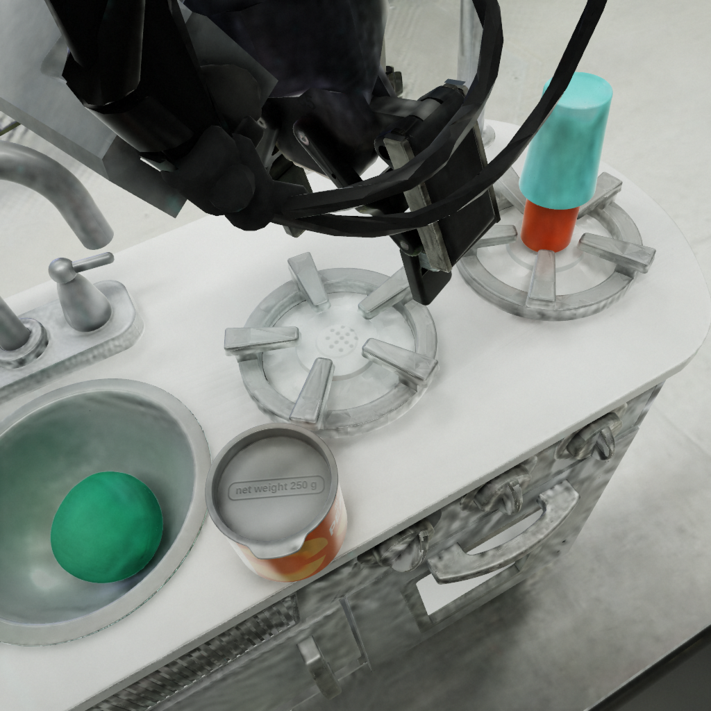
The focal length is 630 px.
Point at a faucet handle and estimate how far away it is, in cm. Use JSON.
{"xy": [80, 291], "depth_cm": 41.3}
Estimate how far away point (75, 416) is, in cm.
43.0
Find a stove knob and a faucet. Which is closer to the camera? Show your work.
Stove knob: pixel (600, 448), depth ≈ 41.9 cm
Faucet: pixel (48, 175), depth ≈ 32.9 cm
Compare the depths: 32.9 < 41.9
Closer to the camera: faucet
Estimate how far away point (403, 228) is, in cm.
16.2
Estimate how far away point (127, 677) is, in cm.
31.9
